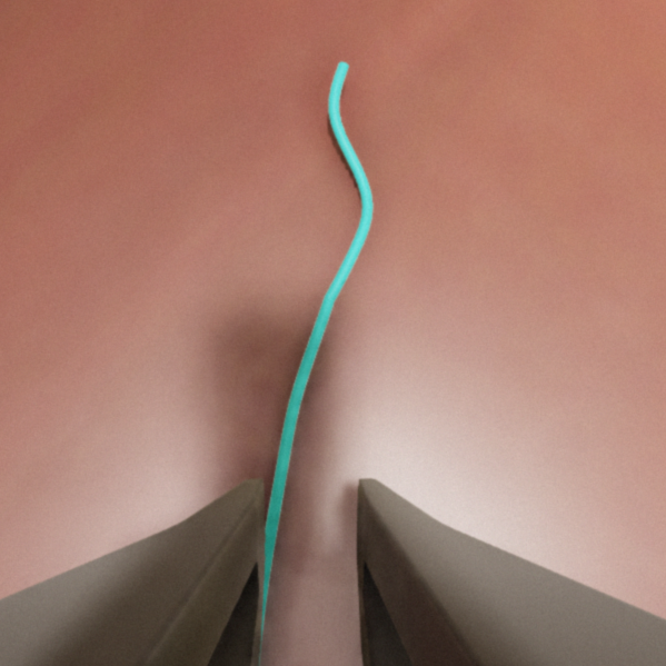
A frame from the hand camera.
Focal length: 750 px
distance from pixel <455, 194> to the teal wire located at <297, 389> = 55 mm
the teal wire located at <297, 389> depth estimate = 146 mm
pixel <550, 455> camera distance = 147 mm
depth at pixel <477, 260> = 159 mm
